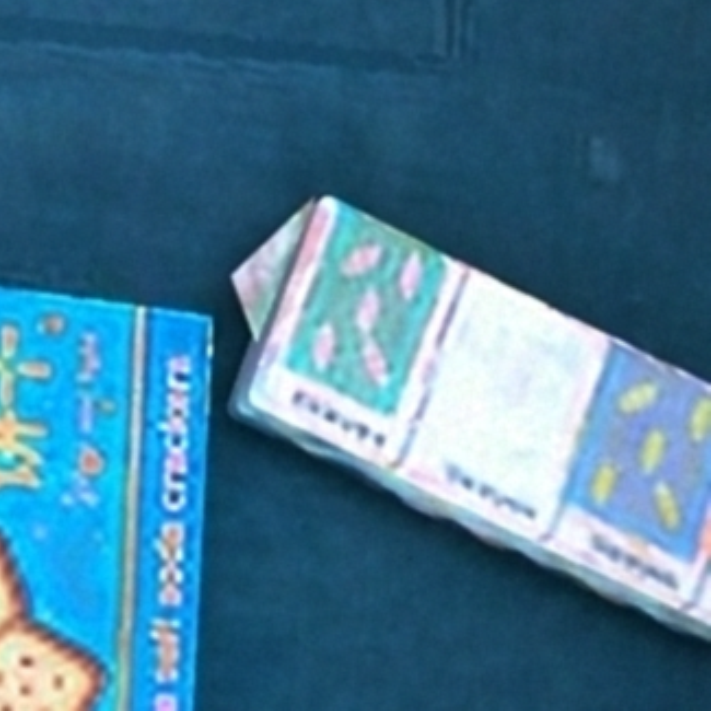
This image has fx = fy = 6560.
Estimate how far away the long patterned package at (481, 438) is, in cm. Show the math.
Physical size: about 8.3 cm
Edge pixels: (441, 520), (547, 306)
Apparent size = sqrt((547 - 441)^2 + (520 - 306)^2) = 239 px
Depth = focal length * physical size / apparent size = 6560 * 8.3 / 239 = 227.8 cm
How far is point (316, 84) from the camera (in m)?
2.321
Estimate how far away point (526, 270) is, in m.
2.325
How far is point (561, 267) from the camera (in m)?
2.329
